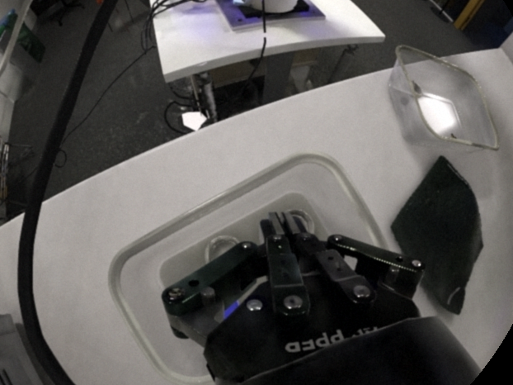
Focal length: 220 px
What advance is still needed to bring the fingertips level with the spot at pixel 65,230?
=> 1.1 cm
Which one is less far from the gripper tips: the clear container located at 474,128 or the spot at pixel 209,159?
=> the spot at pixel 209,159
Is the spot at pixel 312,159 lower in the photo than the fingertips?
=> no
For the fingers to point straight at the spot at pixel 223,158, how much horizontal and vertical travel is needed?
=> left by 4.3 cm and up by 4.3 cm
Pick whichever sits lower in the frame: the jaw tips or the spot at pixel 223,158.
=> the jaw tips
